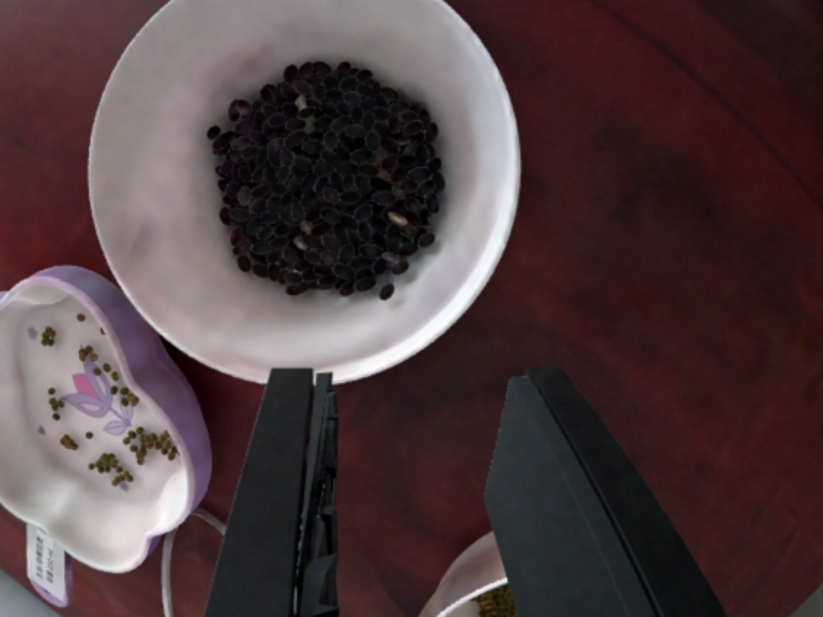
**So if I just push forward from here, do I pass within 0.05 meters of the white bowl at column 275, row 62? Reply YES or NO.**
NO

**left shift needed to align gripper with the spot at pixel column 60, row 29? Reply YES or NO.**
YES

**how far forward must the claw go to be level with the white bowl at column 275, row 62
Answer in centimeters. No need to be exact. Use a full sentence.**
In the gripper's forward direction, the gap from the tips to the white bowl at column 275, row 62 measures 11 centimeters.

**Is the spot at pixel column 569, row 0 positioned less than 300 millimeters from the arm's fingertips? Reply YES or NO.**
YES

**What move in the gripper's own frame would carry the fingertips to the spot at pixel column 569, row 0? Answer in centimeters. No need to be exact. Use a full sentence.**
The gripper should go 7 centimeters to the right, 10 centimeters up and 11 centimeters forward.

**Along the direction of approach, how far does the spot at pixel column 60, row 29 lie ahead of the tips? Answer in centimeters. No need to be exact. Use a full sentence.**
Depth-wise, along the approach, the spot at pixel column 60, row 29 lies in front of the fingers by 16 centimeters.

